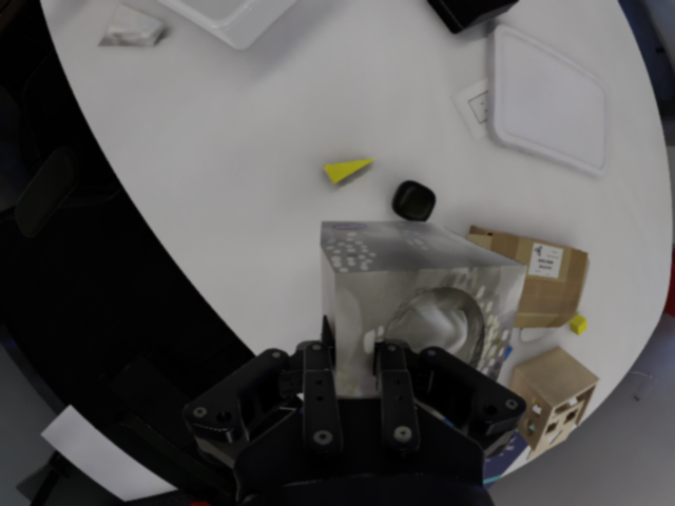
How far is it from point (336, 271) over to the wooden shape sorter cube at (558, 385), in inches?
22 in
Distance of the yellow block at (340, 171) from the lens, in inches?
14 in
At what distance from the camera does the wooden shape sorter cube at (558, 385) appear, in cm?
41 cm
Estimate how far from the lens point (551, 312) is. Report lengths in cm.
41 cm
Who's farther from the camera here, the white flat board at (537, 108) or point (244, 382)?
the white flat board at (537, 108)
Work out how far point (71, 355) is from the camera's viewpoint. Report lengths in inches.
46 in
